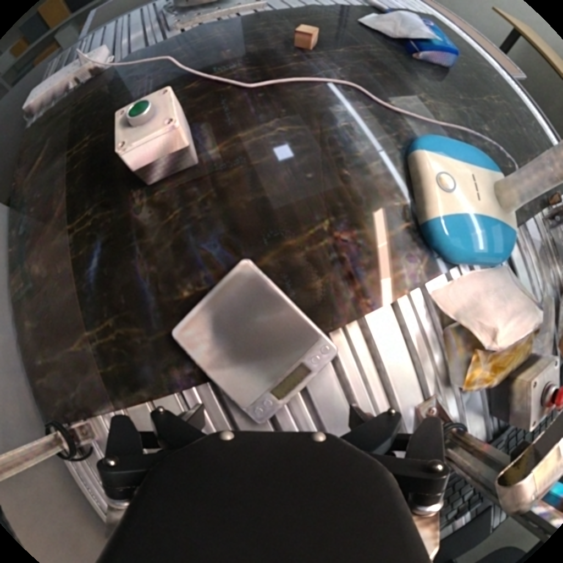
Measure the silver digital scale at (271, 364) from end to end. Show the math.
Real size: about 12.4 cm
Edge pixels: (206, 295), (301, 390)
Apparent size = sqrt((301 - 206)^2 + (390 - 295)^2) = 134 px
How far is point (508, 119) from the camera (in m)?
0.288
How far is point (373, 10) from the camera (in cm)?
32.9
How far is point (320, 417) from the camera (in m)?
0.229
